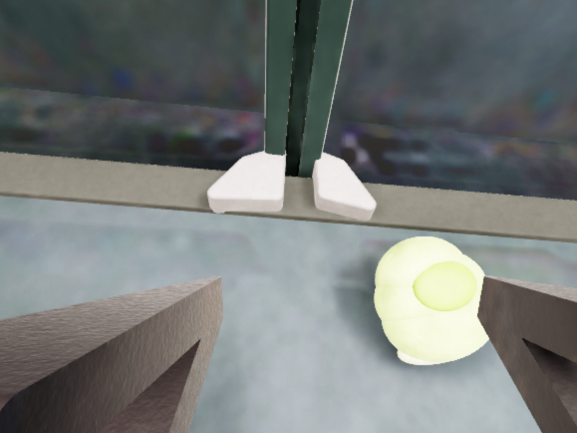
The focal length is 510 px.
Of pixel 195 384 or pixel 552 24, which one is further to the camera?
pixel 552 24

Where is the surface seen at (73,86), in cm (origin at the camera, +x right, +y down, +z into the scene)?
(-12.2, -7.4, 28.9)

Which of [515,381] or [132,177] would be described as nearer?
[515,381]

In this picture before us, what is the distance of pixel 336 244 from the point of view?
0.23 m

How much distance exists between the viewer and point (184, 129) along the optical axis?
289 millimetres

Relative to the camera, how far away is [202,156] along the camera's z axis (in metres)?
0.28

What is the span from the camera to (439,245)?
188 mm

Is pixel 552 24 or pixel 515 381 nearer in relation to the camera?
pixel 515 381

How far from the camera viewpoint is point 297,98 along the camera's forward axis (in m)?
0.20

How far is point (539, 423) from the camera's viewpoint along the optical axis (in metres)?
0.09

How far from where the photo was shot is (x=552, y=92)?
0.858ft

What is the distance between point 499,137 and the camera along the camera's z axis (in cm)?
29.8

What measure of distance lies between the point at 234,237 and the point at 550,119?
18.9 cm

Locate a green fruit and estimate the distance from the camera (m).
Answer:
(442, 325), 0.179 m

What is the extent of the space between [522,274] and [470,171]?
0.270ft

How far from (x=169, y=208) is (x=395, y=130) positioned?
5.62 inches

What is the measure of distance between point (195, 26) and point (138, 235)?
10.3 cm

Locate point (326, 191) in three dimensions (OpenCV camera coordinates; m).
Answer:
(0.016, -0.011, 0.218)
